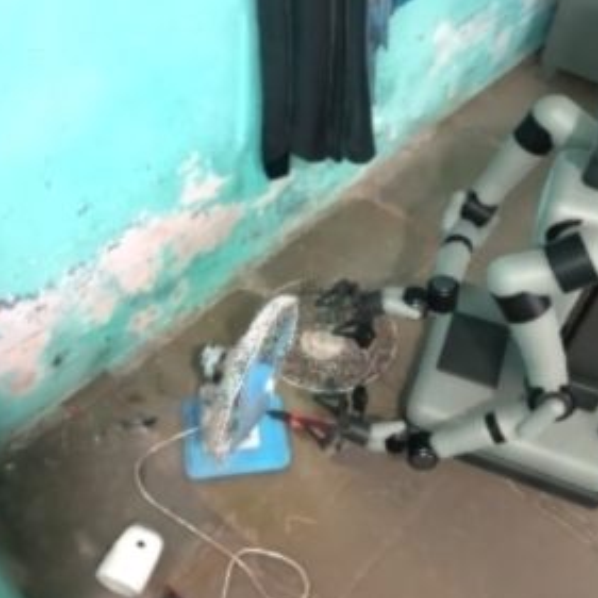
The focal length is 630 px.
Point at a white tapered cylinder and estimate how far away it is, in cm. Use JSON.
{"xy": [124, 579], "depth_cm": 137.5}
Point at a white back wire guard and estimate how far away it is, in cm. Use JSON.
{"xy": [256, 330], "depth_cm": 142.6}
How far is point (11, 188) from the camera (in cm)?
130.1
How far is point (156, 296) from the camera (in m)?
1.856
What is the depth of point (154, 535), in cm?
146.2
